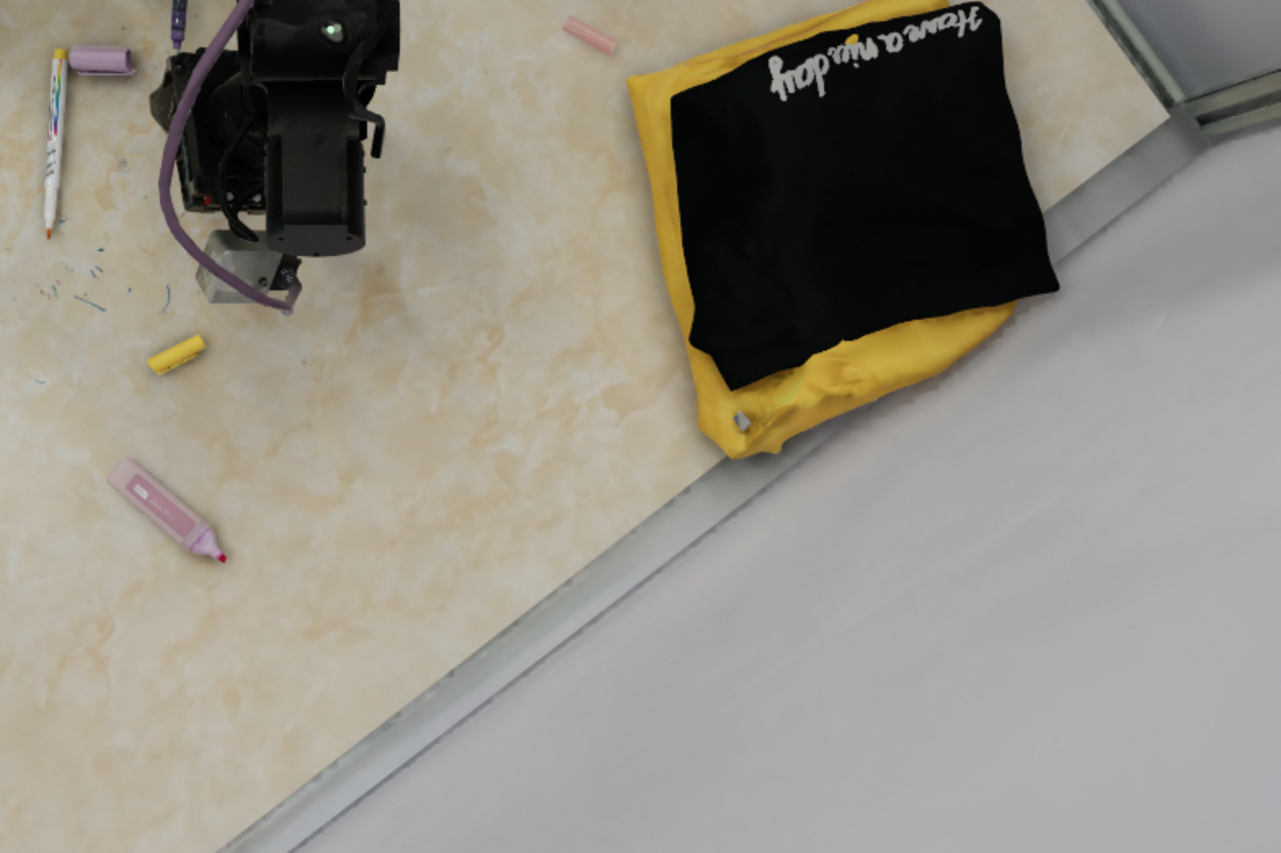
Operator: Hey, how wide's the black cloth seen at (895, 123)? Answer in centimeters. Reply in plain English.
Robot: 25.8 cm
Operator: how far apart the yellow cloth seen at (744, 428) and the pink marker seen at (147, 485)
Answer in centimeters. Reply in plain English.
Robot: Straight line: 42.4 cm.
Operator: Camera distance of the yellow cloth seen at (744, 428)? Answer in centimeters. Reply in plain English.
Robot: The yellow cloth seen at (744, 428) sits about 104.9 cm away.
